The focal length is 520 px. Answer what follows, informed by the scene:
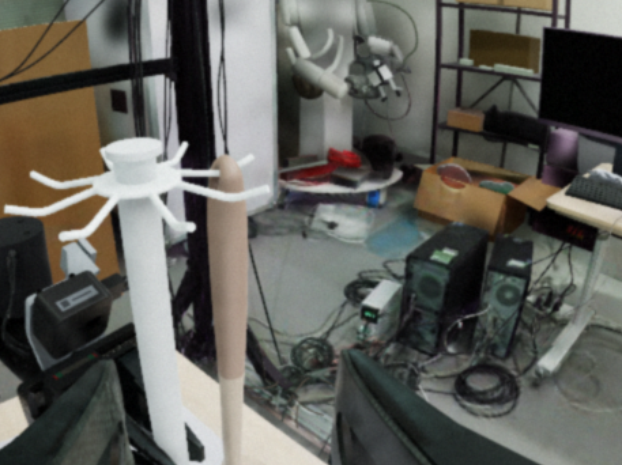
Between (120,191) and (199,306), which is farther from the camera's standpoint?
(199,306)

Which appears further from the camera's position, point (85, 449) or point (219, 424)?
point (219, 424)

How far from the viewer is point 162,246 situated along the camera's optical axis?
22.5 centimetres

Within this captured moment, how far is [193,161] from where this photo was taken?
1.446m

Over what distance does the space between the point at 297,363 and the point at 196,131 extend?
82.4 centimetres

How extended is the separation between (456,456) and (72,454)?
49 millimetres

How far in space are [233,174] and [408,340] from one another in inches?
65.23

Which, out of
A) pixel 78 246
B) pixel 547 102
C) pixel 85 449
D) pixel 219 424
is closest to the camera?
pixel 85 449

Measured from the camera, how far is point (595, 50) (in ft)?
4.614

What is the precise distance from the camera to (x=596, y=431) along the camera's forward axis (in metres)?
1.388

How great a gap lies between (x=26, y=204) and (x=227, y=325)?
69.80 inches

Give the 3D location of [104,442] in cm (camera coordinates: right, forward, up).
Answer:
(-3.2, 7.3, -3.4)

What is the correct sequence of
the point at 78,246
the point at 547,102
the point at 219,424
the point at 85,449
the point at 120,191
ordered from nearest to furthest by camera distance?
the point at 85,449, the point at 120,191, the point at 78,246, the point at 219,424, the point at 547,102

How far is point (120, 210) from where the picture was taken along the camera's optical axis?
0.211 metres

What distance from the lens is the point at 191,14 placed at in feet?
4.187

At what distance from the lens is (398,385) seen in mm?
81

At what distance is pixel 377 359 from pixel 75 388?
1.699 meters

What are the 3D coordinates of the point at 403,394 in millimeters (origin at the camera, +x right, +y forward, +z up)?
(15, 77, -25)

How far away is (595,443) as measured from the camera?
134.2 cm

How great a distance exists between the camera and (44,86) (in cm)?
108.1

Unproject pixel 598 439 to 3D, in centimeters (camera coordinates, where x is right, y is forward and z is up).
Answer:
(91.4, 135.6, -63.1)

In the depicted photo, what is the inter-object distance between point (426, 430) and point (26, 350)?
0.334m

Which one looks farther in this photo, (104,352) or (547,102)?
(547,102)
